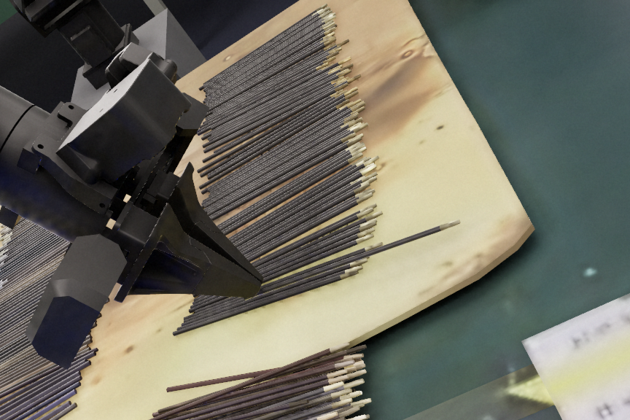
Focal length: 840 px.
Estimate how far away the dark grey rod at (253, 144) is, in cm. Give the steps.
Real size ≈ 13.2 cm
Edge pixels: (200, 176), (347, 90)
Apparent size = sqrt((347 - 200)^2 + (176 - 90)^2) = 170 px
Depth = focal length * real size / apparent size = 840 * 13.2 / 170 = 65.2 cm
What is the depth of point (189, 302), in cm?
55.0
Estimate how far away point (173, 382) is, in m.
0.502
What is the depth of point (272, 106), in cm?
66.6
